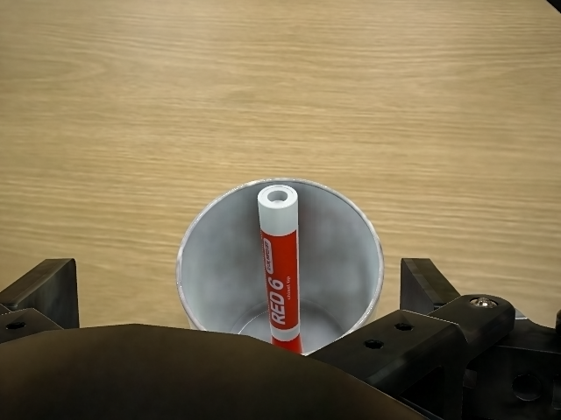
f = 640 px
the spot at pixel x=215, y=234 camera distance (mm) = 306
measured depth of the red marker seen at x=278, y=268 (mm) = 307
closer to camera (the spot at pixel x=170, y=405 vs the spot at pixel x=502, y=209) = spot at pixel x=170, y=405
